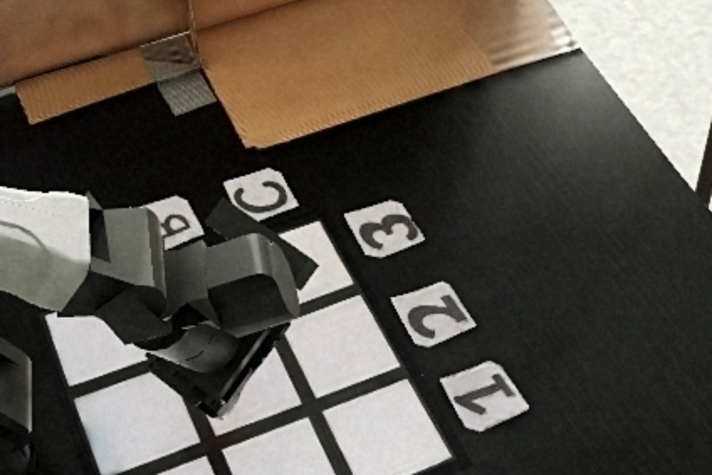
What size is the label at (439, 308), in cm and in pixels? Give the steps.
Physical span ≈ 5.9 cm
Edges: (405, 325), (458, 300)
Span in pixels = √((458 - 405)² + (325 - 300)²) = 59 px
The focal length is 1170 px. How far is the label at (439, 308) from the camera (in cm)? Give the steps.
Depth = focal length × physical span / span in pixels = 1170 × 5.9 / 59 = 117.0 cm
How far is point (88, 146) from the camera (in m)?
1.242
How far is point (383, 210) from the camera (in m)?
1.183
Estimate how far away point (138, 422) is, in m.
1.051
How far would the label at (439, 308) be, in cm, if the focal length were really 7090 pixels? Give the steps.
Depth = focal length × physical span / span in pixels = 7090 × 5.9 / 59 = 709.0 cm
